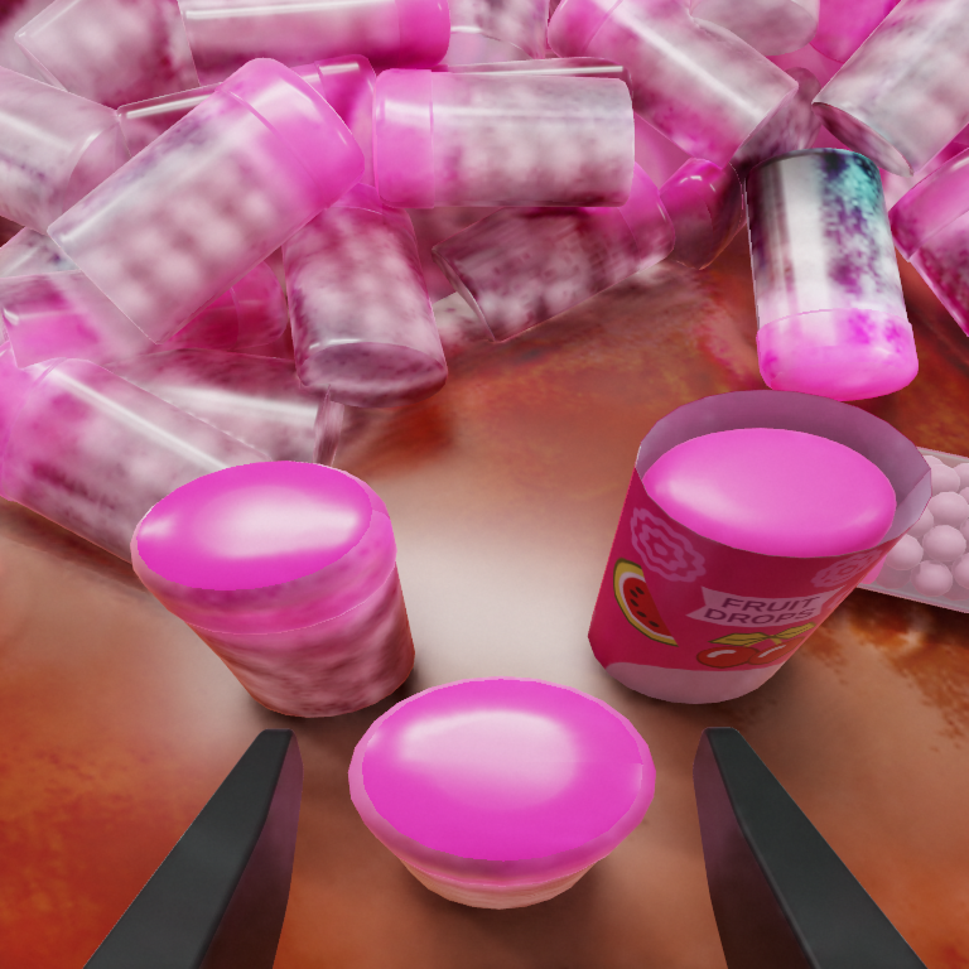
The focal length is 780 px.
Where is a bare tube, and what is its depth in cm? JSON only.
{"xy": [515, 755], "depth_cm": 9.1}
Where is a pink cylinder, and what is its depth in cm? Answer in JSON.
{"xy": [734, 625], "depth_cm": 12.2}
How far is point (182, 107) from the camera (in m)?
0.186
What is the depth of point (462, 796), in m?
0.088
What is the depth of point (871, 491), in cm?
11.0
